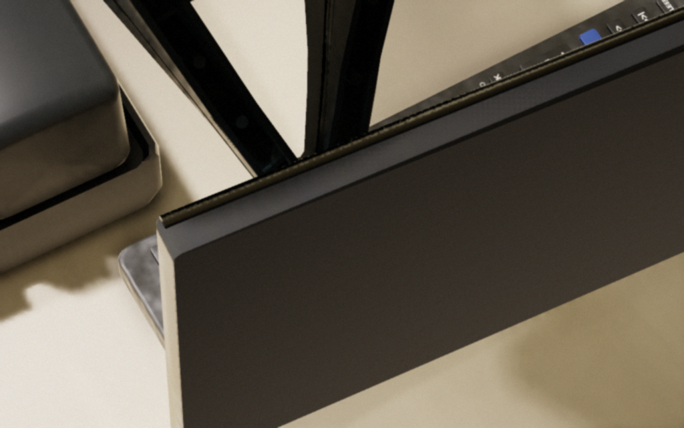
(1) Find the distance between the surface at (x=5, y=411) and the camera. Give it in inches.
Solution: 23.7
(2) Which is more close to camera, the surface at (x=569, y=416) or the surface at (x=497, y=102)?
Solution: surface at (x=497, y=102)
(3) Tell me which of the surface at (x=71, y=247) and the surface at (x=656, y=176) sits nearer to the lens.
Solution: surface at (x=656, y=176)
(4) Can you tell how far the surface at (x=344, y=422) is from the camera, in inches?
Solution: 23.8
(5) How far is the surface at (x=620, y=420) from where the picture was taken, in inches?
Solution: 23.9
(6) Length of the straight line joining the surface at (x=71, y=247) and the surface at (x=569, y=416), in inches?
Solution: 6.0
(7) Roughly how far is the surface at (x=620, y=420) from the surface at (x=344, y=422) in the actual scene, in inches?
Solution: 3.1
